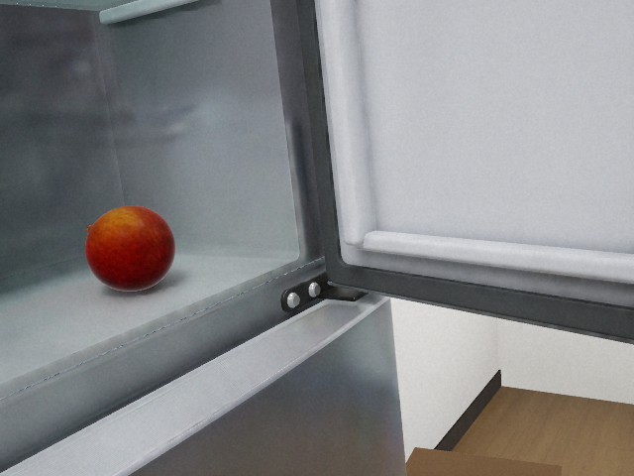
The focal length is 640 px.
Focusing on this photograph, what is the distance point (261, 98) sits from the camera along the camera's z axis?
1.887 ft

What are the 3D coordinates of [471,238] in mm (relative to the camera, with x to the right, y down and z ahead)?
(113, 0, 471)

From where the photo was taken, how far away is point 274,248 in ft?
1.985

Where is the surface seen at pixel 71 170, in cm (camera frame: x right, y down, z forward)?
(-24.8, -6.9, 64.8)

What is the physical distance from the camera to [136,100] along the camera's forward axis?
66.7 cm

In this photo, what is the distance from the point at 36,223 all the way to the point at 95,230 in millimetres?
148

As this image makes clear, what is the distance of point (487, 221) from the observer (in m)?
0.457

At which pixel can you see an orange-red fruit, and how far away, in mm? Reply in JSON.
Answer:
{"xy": [142, 255], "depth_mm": 500}

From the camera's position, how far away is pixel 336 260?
0.584 metres

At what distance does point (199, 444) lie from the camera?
38.6 cm

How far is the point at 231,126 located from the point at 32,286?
0.773ft

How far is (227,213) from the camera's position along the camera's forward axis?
0.630m

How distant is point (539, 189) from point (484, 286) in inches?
3.32

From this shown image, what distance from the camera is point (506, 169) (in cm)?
43.6

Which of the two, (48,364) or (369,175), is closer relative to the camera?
(48,364)

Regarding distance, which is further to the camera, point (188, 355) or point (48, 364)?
point (188, 355)

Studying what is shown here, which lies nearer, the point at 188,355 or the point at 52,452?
the point at 52,452

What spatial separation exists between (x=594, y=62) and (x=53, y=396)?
0.379 m
